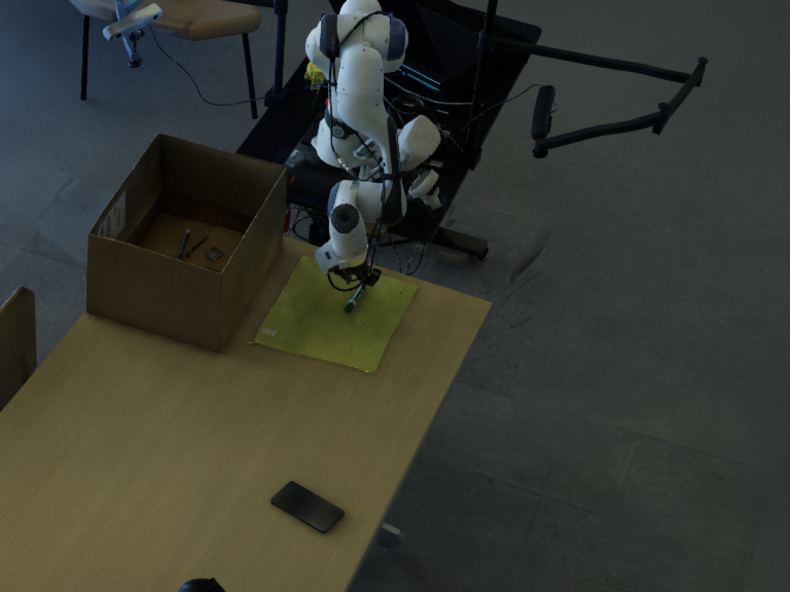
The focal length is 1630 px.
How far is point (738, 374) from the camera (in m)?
5.182
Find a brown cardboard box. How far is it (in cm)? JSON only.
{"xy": [165, 192], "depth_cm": 429.5}
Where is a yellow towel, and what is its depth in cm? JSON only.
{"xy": [303, 309], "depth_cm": 411.3}
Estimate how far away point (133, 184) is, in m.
4.074
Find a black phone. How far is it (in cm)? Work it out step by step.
Location: (331, 515)
Edges: (279, 490), (336, 524)
Apparent size = sqrt((336 - 279)^2 + (524 - 490)^2) = 66 px
Actual size ≈ 15.5 cm
Depth = focal length * actual size / apparent size = 1630 * 15.5 / 66 = 382.8 cm
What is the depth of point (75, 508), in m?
3.560
